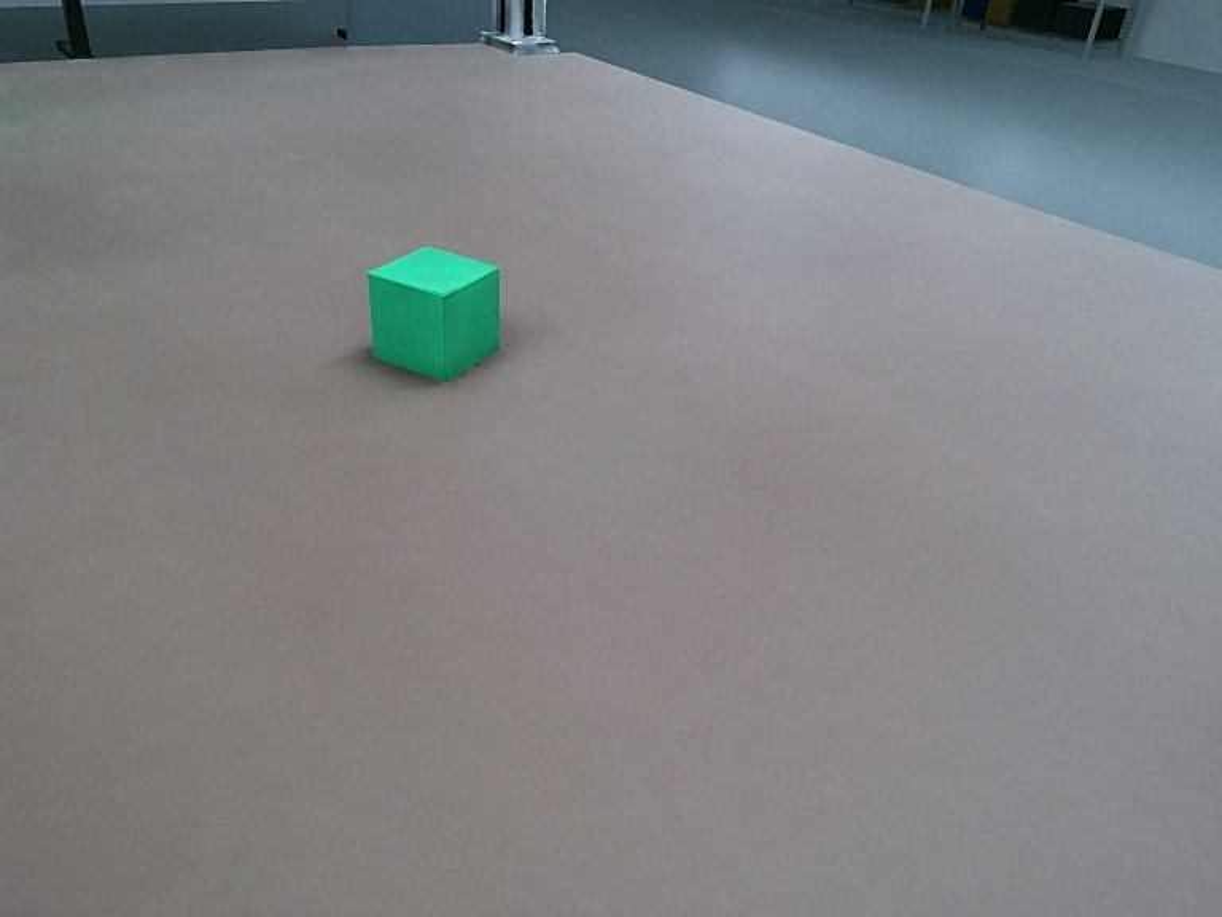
To pick up the green cube at (x=455, y=327), how wide is it across?
Around 49 millimetres, I'd say.

From this vantage point, how far off is the green cube at (x=455, y=327)?
The camera is 356 millimetres from the green cube at (x=455, y=327).

